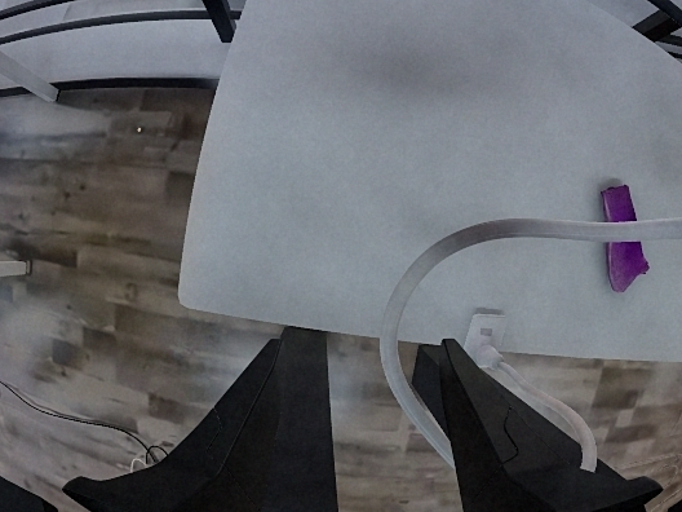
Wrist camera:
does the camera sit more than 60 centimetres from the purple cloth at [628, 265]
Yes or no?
No
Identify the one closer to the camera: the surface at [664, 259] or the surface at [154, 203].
surface at [664, 259]
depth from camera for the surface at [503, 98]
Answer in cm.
42.2
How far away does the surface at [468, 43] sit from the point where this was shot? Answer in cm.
41.8
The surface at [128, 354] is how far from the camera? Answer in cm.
116.4
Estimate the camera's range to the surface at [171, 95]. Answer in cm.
115.5
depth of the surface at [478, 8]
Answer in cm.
41.8
